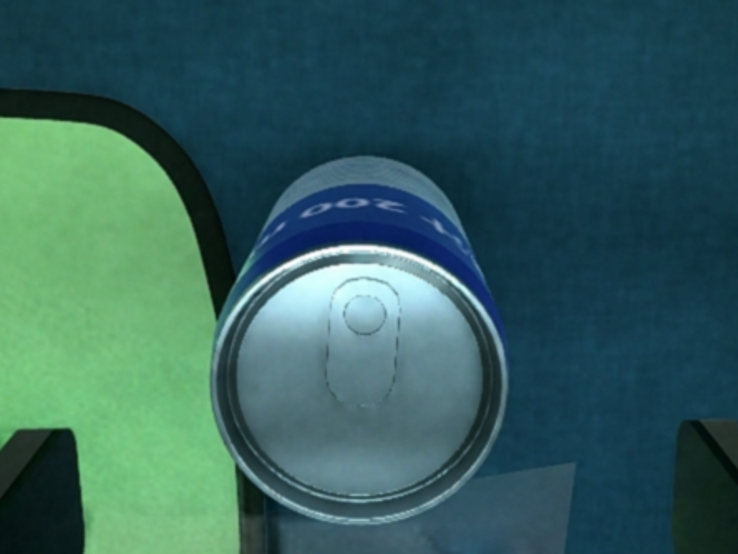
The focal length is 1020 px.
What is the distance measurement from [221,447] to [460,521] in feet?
0.237

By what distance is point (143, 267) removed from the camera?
274 mm

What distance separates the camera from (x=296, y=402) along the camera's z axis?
17.9 centimetres

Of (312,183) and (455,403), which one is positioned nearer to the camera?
(455,403)

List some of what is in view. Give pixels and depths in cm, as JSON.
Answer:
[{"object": "drink can", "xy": [332, 286], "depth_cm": 17.4}]

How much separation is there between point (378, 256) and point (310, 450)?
3.7 centimetres

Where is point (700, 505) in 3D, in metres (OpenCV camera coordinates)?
(0.044, 0.030, 0.135)

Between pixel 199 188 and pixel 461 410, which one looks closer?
pixel 461 410

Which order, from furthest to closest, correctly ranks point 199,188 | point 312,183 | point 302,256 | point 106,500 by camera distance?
point 106,500 > point 199,188 > point 312,183 > point 302,256

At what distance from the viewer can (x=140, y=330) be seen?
279 millimetres

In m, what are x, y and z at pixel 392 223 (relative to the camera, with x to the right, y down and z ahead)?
(0.004, -0.010, 0.181)

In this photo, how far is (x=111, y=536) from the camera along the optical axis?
29.4cm

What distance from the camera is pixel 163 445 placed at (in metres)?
0.287

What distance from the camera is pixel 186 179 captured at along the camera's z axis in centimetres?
26.8

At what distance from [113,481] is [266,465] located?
0.400 ft

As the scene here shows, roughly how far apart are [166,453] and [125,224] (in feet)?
0.217

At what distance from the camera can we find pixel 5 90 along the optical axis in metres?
0.263

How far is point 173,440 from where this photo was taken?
11.29 inches
